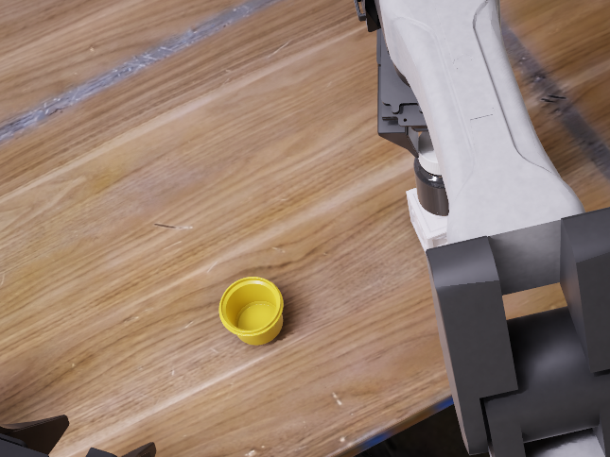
**please estimate depth for the yellow container at x=262, y=316**
100.8 centimetres

**Along the viewing direction, how far away is the spot at pixel x=299, y=342?**
99.3 centimetres

**Let me know the depth of the spot at pixel x=358, y=390.**
96.1 centimetres

